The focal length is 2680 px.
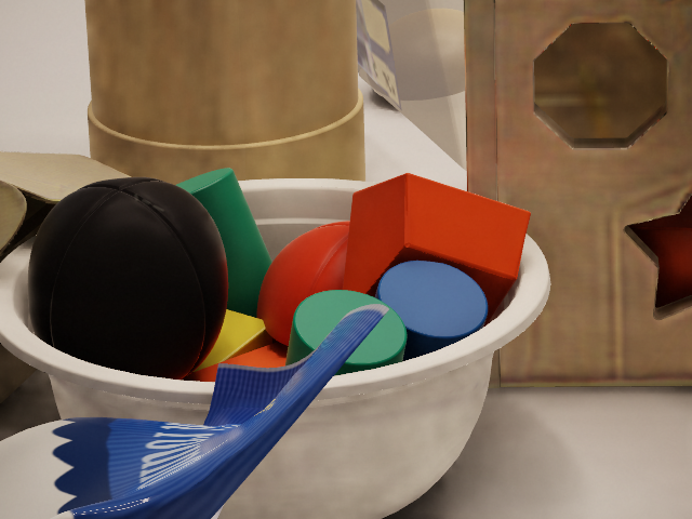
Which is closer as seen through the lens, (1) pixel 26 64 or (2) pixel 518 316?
(2) pixel 518 316

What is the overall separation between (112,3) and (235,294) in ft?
0.46

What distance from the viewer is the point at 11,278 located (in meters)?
0.74

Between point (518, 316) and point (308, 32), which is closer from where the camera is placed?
point (518, 316)

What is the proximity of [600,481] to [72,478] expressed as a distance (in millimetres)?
210

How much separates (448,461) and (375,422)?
41 millimetres

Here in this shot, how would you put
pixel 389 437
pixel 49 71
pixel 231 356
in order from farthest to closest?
pixel 49 71, pixel 231 356, pixel 389 437

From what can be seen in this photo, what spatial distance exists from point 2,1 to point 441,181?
1.027 feet

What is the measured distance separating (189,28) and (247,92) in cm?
2.8

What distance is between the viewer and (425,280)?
2.350ft

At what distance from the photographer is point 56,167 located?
821mm

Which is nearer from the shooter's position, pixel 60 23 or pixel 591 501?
pixel 591 501

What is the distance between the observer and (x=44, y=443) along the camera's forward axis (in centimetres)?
60.5

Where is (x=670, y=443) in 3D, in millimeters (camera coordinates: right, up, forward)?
(94, -53, 773)

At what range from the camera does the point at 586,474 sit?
75.7cm

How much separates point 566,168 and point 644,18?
0.165 feet

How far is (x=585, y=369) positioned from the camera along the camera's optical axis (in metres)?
0.81

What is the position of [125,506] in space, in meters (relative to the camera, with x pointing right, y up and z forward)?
(-0.044, -0.049, 0.536)

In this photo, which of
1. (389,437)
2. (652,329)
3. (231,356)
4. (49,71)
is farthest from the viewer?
(49,71)

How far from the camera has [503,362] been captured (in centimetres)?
80.8

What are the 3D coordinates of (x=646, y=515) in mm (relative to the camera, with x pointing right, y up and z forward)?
(82, -70, 733)

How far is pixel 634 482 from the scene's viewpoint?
751 millimetres

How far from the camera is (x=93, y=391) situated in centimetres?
70.2
